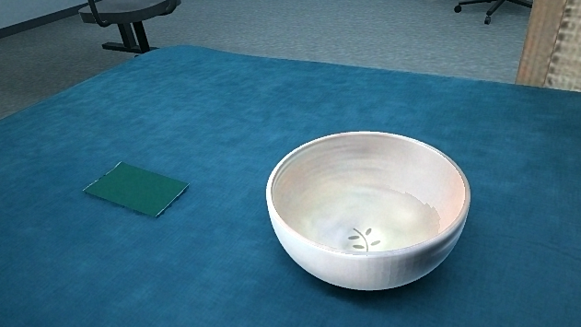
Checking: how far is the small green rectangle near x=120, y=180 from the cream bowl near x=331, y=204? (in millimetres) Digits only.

195

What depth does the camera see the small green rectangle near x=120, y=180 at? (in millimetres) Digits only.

360

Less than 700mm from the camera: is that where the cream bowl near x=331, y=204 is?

yep

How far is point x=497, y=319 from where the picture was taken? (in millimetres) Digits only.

218

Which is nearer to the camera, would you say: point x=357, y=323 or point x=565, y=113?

point x=357, y=323

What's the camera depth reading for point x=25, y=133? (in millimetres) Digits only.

461

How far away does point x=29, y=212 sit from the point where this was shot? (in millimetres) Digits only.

338

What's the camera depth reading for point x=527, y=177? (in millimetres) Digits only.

312

